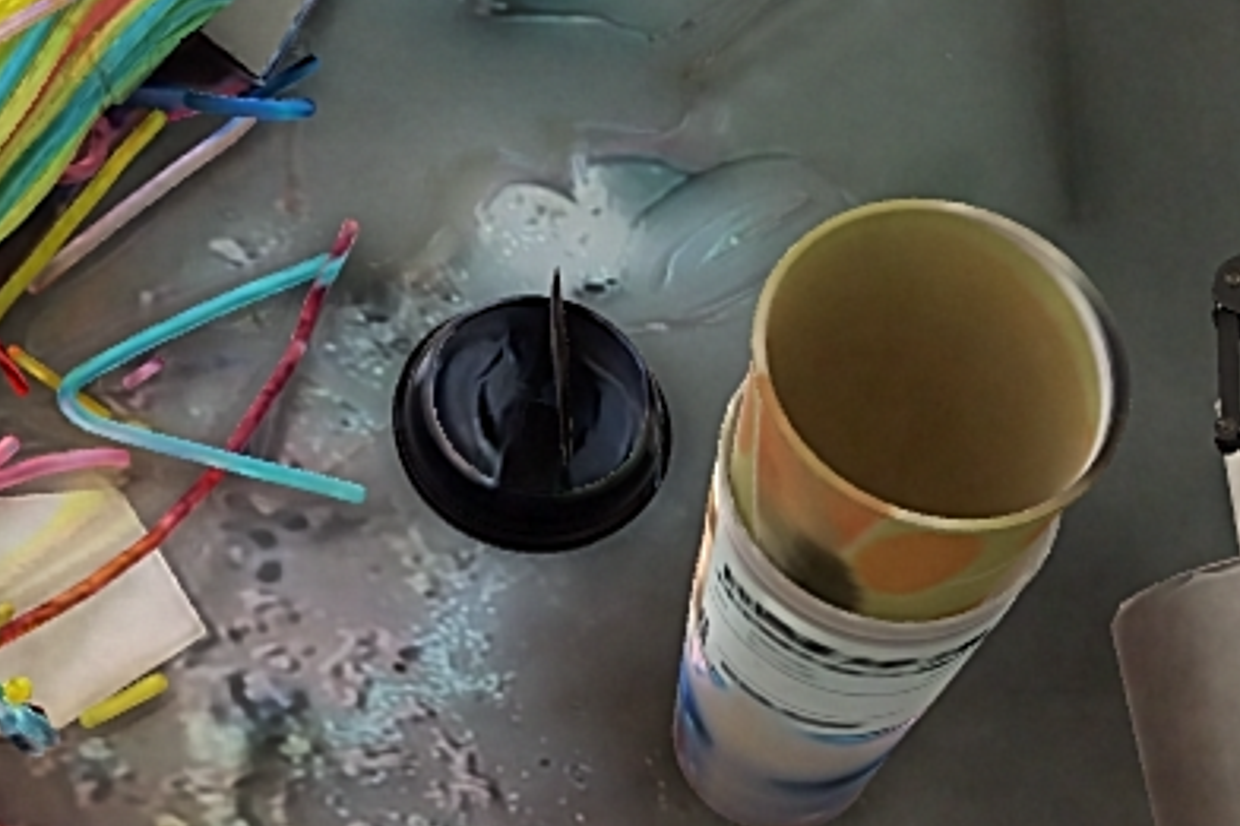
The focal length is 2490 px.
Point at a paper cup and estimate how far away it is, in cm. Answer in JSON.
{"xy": [982, 431], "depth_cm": 62.5}
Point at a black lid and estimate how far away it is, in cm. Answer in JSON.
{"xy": [517, 441], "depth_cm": 77.2}
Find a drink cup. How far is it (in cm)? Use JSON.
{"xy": [789, 764], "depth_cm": 68.3}
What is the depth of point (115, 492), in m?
0.774
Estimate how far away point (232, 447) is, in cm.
77.7
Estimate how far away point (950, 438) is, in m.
0.637
